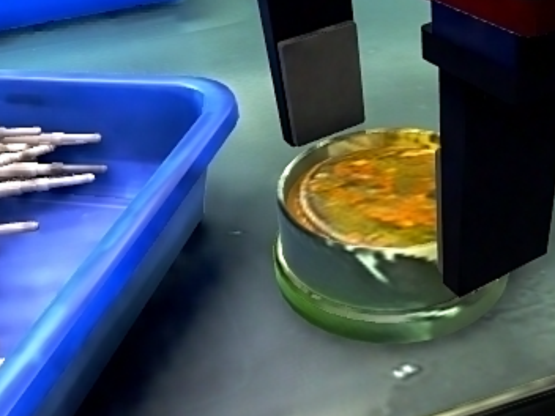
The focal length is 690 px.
The point at <328, 226> sits 0.19 m from the camera.
The distance from the point at <461, 191> to the point at <328, 226> is 0.06 m.
Seen from the camera, the point at <301, 182> lies at a depth of 0.22 m.
Of the point at <93, 196> and the point at <475, 412>, the more distant from the viewpoint is the point at <93, 196>.
From the lens, the point at <453, 415> is about 0.17 m away.
